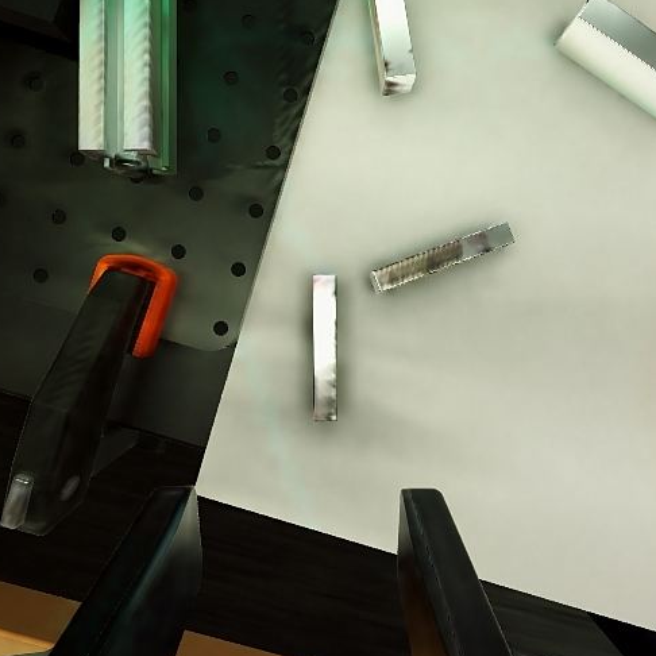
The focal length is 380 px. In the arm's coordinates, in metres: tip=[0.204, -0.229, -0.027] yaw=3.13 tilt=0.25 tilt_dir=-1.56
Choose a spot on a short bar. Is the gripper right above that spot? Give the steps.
Short bar: at (323, 379)
Spot straight below the gripper: (314, 417)
Offset right in the image ≈ 0.004 m
Offset up in the image ≈ 0.015 m
Image right, in the arm's axes = (cos(yaw), sin(yaw)) = (cos(3.13), sin(3.13)) = (-1.000, 0.012)
Image up, in the arm's axes = (-sin(yaw), cos(yaw)) = (-0.012, -1.000)
Move = offset right × image right + offset up × image up = 0.004 × (-1.000, 0.012) + 0.015 × (-0.012, -1.000) = (-0.004, -0.015) m
Goal = tip + move = (0.204, -0.229) + (-0.004, -0.015) = (0.200, -0.244) m
Distance to move = √((-0.004)² + (-0.015)²) = 0.016 m
Lined up (within 0.02 m)? 0.016 < 0.02, so yes
